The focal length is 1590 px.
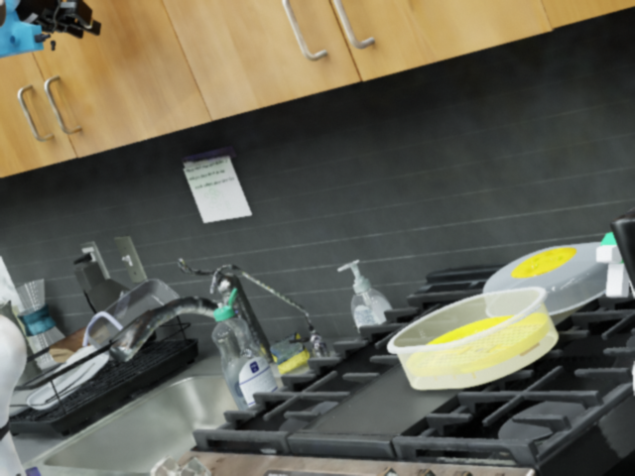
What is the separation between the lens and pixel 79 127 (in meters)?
2.78

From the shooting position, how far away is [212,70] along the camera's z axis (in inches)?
94.85

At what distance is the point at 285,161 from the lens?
2888 millimetres

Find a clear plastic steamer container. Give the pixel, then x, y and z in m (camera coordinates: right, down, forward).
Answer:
(503, 342), at (0.235, 0.132, 2.002)

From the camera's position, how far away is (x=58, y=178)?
3577 mm

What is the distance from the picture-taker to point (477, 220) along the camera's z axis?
2.56 metres

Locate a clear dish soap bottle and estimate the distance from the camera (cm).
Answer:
(245, 358), 251.1 cm

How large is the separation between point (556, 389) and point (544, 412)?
0.17 meters

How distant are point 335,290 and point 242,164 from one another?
30.0 cm

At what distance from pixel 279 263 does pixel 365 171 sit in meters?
0.39

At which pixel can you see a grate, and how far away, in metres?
(609, 312), 2.101 metres

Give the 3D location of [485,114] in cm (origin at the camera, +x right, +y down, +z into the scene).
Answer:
(25.9, -19.0, 243.8)

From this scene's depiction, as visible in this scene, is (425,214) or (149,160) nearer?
(425,214)

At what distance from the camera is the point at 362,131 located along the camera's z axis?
2683mm

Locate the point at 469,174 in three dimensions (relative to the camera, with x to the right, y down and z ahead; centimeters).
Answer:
(24.2, -10.2, 252.3)

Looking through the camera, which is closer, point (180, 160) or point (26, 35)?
point (26, 35)

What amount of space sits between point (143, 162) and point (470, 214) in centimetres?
93.7

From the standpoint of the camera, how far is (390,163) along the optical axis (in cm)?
266.2

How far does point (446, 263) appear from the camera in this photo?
104.73 inches

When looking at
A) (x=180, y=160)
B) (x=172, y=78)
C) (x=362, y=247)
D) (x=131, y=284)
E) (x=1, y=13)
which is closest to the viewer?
(x=1, y=13)
